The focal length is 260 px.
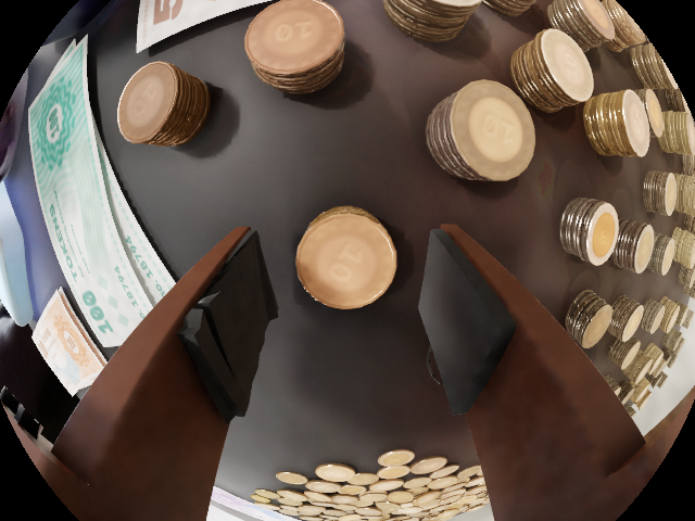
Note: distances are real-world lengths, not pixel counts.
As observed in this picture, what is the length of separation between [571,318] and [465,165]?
0.345 feet

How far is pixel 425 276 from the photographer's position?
0.216 ft

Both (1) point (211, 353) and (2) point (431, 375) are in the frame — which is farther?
(2) point (431, 375)

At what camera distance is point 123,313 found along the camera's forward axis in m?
0.09

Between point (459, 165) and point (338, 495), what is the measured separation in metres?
0.24

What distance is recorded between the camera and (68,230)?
0.08 metres

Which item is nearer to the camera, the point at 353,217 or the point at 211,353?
the point at 211,353

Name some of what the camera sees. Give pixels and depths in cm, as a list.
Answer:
- green note (111, 279): 8.4 cm
- stacked coin (147, 122): 5.0 cm

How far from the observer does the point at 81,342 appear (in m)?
0.10

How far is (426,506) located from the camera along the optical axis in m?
0.17

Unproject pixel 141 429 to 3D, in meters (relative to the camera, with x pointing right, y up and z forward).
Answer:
(-0.024, -0.019, 0.018)

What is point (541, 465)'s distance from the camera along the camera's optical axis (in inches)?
0.71

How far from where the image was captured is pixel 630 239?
0.07m

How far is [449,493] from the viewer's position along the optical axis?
0.16 m

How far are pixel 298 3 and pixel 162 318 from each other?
80 millimetres

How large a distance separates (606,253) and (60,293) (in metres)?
0.29

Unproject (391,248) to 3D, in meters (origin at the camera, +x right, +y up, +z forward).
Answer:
(0.011, 0.003, 0.065)

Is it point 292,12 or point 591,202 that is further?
point 591,202
